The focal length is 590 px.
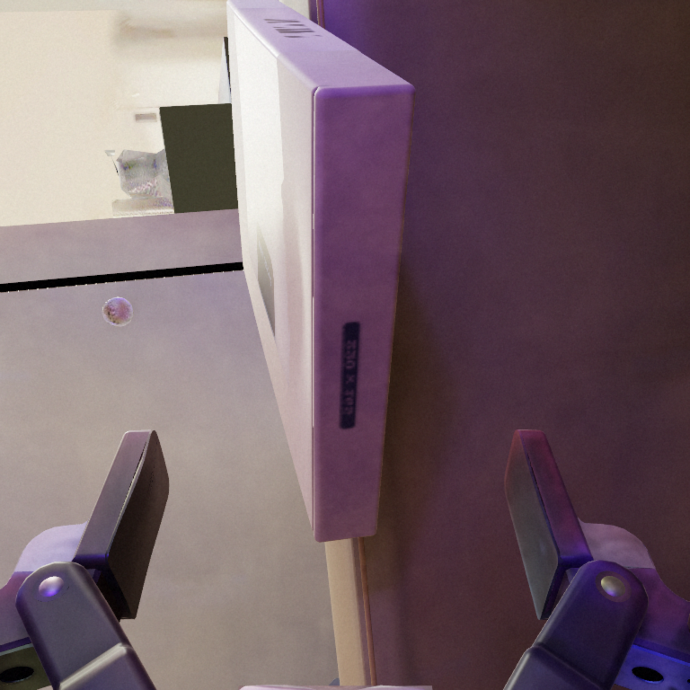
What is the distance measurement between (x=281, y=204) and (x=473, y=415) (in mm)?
145

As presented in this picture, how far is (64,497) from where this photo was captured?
146.0cm

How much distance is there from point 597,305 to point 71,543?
26.1 centimetres

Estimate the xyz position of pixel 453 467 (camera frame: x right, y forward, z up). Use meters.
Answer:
(0.053, 0.293, -0.060)

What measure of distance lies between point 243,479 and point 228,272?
0.542 meters

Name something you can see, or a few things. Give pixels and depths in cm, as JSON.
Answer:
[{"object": "flat white box", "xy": [319, 132], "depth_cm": 13.9}]

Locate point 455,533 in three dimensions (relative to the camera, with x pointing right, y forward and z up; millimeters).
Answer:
(56, 298, -94)

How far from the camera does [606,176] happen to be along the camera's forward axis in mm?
288

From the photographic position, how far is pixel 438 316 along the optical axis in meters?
0.281

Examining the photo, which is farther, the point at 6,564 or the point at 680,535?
the point at 6,564

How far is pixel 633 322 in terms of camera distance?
0.993ft

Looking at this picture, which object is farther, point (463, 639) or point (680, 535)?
point (680, 535)

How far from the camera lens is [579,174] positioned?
0.935 ft

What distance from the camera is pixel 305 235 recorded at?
170 millimetres

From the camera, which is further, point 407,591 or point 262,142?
point 407,591

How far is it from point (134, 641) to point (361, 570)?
154.6 cm

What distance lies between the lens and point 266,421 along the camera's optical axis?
155.4cm

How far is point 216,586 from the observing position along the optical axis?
1.598 meters
